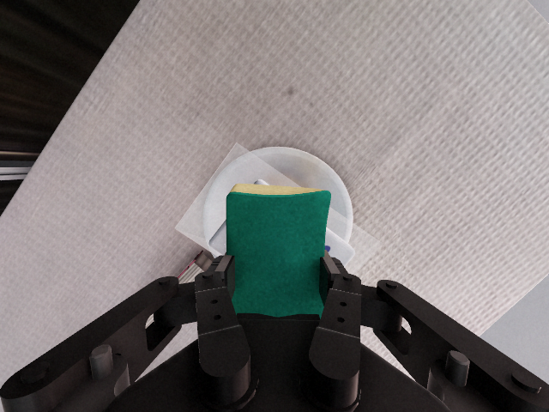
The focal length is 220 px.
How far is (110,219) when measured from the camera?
0.911ft

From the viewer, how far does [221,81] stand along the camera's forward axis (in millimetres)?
250

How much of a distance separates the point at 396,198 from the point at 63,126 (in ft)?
1.303

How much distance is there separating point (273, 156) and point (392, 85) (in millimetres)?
155

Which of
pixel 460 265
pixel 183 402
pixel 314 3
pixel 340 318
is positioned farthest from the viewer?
pixel 460 265

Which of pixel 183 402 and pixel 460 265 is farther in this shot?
pixel 460 265

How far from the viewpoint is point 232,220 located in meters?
0.132

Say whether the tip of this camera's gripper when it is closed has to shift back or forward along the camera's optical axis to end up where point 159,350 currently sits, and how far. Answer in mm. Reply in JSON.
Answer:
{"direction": "back", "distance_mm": 58}

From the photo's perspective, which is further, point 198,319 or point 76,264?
point 76,264

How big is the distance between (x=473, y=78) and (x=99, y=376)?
37.7 centimetres

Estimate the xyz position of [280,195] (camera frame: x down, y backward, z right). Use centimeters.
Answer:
(-0.6, -12.8, 0.4)

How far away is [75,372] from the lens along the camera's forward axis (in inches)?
2.38

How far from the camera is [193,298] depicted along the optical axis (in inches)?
4.04

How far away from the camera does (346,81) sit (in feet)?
0.815

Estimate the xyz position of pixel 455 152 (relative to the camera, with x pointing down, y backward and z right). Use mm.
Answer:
(-63, -262, 212)

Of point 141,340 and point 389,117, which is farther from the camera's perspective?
point 389,117

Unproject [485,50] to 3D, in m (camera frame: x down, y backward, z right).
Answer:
(-0.168, -0.242, 0.229)

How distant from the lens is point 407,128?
25.7 centimetres

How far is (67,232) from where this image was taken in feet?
0.920

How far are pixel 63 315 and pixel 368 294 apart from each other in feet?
1.307

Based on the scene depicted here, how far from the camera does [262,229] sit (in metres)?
0.132

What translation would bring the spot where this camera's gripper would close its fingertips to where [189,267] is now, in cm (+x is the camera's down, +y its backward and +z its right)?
(3.1, -10.7, -10.0)

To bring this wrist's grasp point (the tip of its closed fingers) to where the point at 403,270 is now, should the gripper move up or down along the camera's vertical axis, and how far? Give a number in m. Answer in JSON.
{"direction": "down", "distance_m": 0.044}

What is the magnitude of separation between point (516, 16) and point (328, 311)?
0.371 metres

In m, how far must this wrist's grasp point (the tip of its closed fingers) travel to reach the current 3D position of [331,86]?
0.208

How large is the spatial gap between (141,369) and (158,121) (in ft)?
0.815

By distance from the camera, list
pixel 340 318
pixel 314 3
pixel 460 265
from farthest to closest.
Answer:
pixel 460 265 → pixel 314 3 → pixel 340 318
